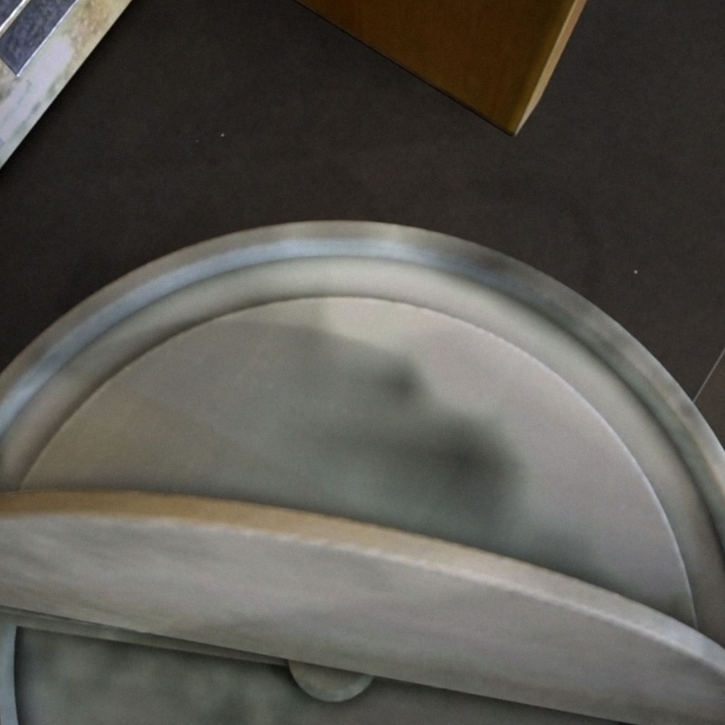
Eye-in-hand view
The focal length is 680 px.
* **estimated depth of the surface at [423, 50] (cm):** 26.6
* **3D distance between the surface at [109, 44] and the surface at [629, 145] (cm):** 22.1
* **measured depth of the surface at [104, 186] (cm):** 27.9
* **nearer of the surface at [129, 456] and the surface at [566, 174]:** surface at [129, 456]
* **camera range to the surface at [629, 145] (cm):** 28.0
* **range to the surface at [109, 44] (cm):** 28.8
